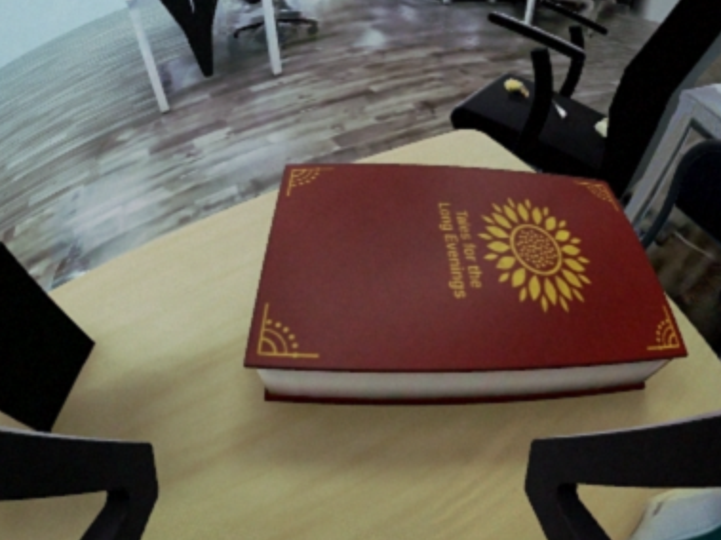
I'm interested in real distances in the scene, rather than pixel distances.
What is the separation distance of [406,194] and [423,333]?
4.34 inches

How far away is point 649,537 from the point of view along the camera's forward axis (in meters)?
0.141

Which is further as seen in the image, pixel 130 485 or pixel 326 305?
pixel 326 305

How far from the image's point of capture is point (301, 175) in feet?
0.929

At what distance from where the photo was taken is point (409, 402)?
22.9 cm

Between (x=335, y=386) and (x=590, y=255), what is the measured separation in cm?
19.2

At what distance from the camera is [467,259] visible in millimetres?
233

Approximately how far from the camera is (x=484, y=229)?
0.250m

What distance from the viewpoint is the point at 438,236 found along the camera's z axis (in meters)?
0.245

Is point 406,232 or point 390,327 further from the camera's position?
point 406,232

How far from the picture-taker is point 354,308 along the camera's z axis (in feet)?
0.690

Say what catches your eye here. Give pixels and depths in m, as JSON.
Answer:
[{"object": "black pen holder", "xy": [4, 314], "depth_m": 0.163}, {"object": "thick red book", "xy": [577, 297], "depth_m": 0.216}]

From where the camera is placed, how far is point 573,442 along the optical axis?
0.064 metres

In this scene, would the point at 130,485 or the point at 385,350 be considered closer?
the point at 130,485

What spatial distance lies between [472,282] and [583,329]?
74 mm

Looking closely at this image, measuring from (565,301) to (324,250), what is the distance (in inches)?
6.01

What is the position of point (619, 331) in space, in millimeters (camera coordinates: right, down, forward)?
(160, 36, 200)

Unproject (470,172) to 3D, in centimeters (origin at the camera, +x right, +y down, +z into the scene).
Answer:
(8.7, -7.6, 28.9)
